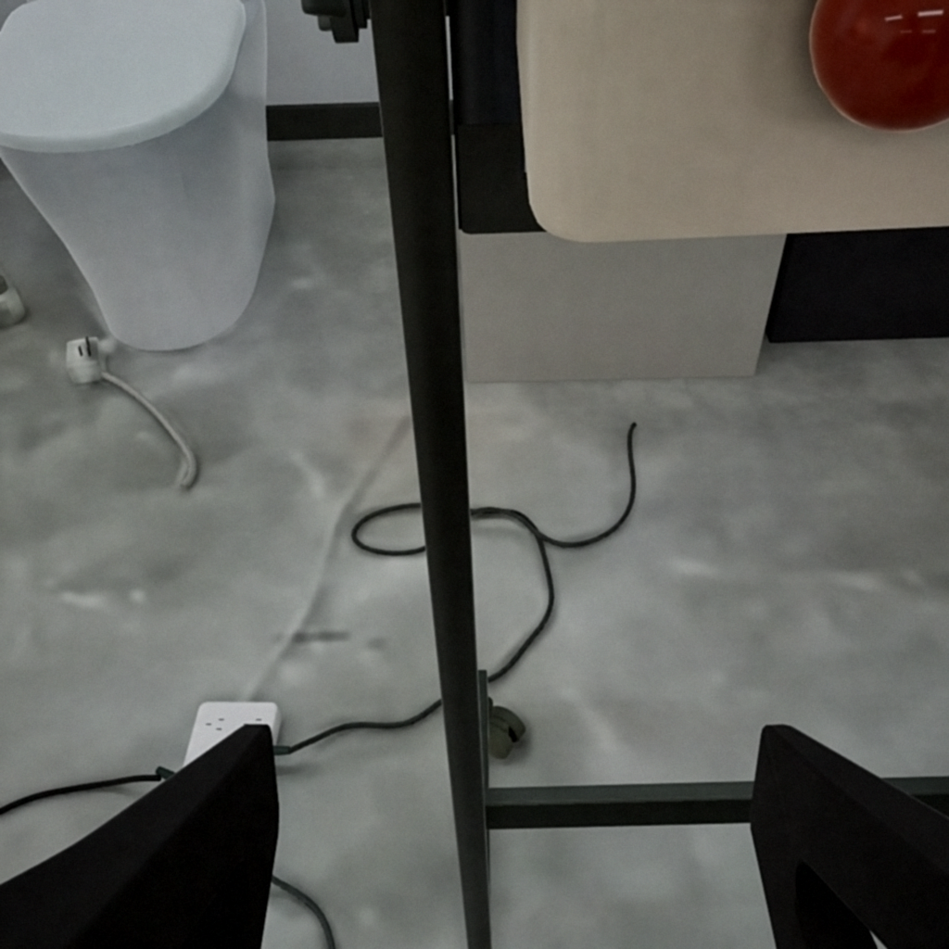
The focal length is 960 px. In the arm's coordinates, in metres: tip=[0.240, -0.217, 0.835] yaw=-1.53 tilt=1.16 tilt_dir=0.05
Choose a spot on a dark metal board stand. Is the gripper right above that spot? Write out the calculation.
Dark metal board stand: pixel (474, 731)
Going straight down, the gripper lands: below the image
Error right in the image ≈ -0.016 m
Error up in the image ≈ 0.205 m
Image right, in the arm's axes = (cos(yaw), sin(yaw)) = (cos(-1.53), sin(-1.53)) = (0.041, -0.999)
Image up, in the arm's axes = (-sin(yaw), cos(yaw)) = (0.999, 0.041)
Move = error right × image right + error up × image up = -0.016 × (0.041, -0.999) + 0.205 × (0.999, 0.041) = (0.204, 0.024) m
New position = tip + move = (0.240, -0.217) + (0.204, 0.024) = (0.444, -0.193) m
Distance to move = √(0.204² + 0.024²) = 0.205 m
Lined up (within 0.02 m)? 0.205 ≥ 0.02, so no
